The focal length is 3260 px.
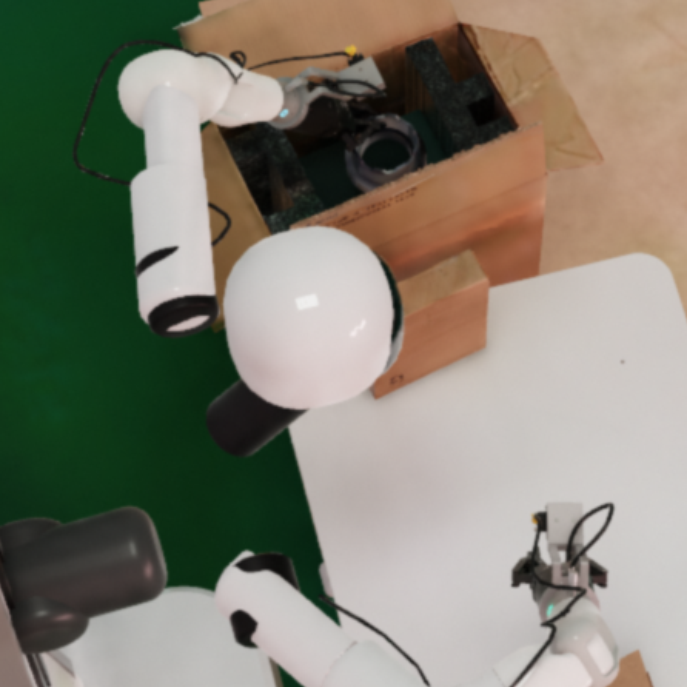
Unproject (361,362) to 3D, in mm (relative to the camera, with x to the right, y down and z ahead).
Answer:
(20, 22, 3654)

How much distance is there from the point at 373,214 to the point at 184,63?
50.8 centimetres

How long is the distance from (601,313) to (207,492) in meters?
0.92

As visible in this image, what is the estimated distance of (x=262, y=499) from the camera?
5.32 m

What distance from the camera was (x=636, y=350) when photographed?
15.283 ft

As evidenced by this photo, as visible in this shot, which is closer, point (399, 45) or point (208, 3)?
point (399, 45)

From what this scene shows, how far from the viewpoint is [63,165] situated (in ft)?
18.27

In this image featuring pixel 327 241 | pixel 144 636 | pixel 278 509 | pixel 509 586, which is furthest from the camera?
pixel 278 509

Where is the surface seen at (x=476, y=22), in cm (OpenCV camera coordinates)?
(22.4, -54.0, 547.7)

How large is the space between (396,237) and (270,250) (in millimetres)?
1040

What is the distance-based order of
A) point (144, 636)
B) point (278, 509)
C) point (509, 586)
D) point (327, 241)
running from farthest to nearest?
point (278, 509), point (144, 636), point (509, 586), point (327, 241)

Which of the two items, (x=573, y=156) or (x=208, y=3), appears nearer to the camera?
(x=573, y=156)

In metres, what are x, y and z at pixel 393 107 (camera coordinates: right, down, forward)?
(0.076, -0.360, 4.964)

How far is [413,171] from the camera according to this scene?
475.0 cm

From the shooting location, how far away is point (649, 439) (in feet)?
15.10

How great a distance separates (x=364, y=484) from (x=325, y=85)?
562 mm

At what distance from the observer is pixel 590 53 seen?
544.9 cm

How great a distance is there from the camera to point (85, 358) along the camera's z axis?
542.8 cm

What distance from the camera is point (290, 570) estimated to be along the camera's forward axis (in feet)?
12.72

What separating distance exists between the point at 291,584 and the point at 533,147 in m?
1.00

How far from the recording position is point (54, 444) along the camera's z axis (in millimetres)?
5368

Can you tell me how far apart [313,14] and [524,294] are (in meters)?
0.52

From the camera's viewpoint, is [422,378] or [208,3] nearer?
[422,378]
